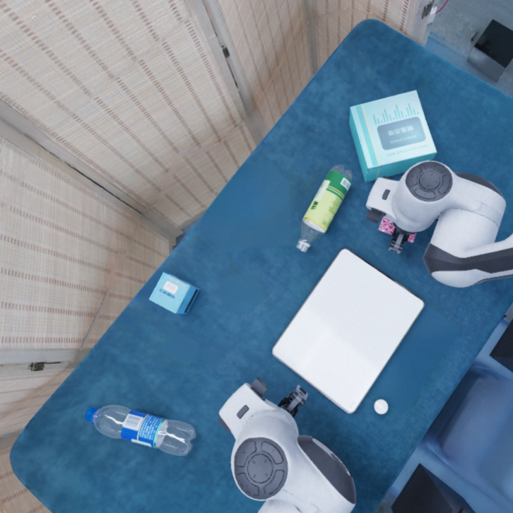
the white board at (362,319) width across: 22.5 centimetres
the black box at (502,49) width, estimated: 16.0 centimetres
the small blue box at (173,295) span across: 7.1 centimetres
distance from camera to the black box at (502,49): 190.4 centimetres
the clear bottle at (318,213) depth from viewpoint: 105.2 centimetres
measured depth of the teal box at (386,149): 104.3 centimetres
